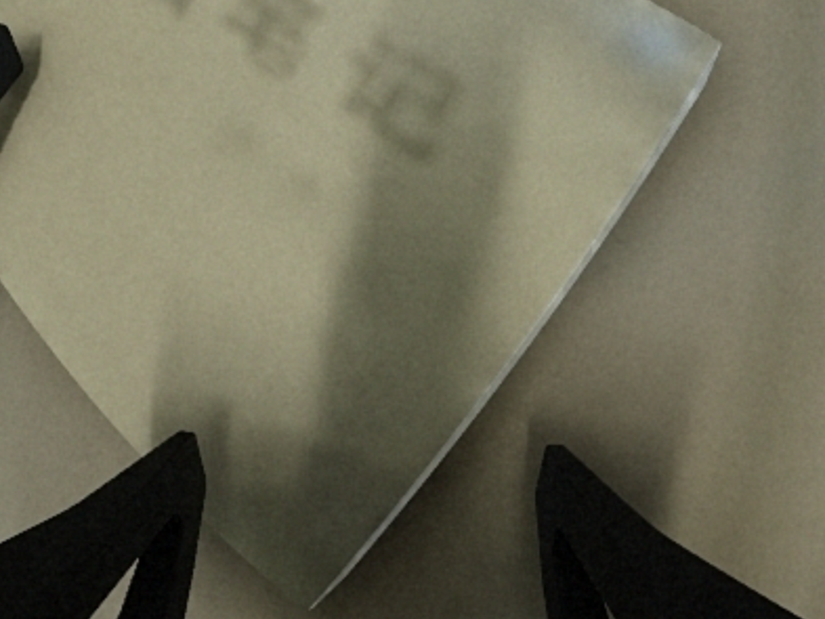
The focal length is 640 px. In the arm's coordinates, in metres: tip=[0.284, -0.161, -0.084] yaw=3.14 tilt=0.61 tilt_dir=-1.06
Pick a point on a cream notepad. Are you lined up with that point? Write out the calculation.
Cream notepad: at (278, 55)
Where the gripper would land if lowered vertically: (379, 461)
Gap right in the image ~ -0.025 m
Gap up in the image ~ 0.079 m
Image right, in the arm's axes = (cos(yaw), sin(yaw)) = (cos(3.14), sin(3.14)) = (-1.000, 0.002)
Image up, in the arm's axes = (-sin(yaw), cos(yaw)) = (-0.002, -1.000)
Move = gap right * image right + gap up * image up = -0.025 * (-1.000, 0.002) + 0.079 * (-0.002, -1.000) = (0.025, -0.079) m
New position = tip + move = (0.284, -0.161) + (0.025, -0.079) = (0.309, -0.240) m
Length of the move = sqrt(0.025**2 + (-0.079)**2) = 0.083 m
Lined up (within 0.02 m)? 0.083 >= 0.02, so no
